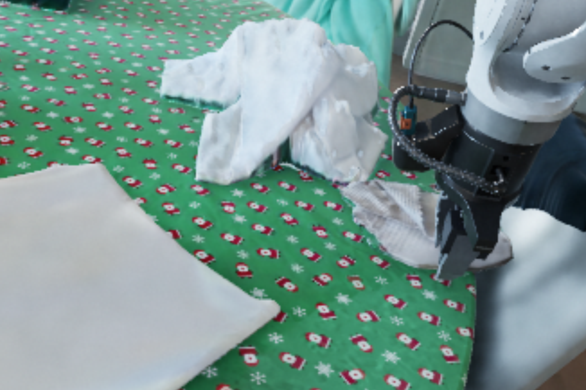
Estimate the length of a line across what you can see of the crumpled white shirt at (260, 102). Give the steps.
Actual span ≈ 26.1 cm
Opposite edges: (172, 102), (379, 102)
Span in pixels = 379 - 172 = 207 px
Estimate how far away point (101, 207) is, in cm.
60.9
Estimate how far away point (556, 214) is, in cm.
63.3
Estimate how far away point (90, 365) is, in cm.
45.7
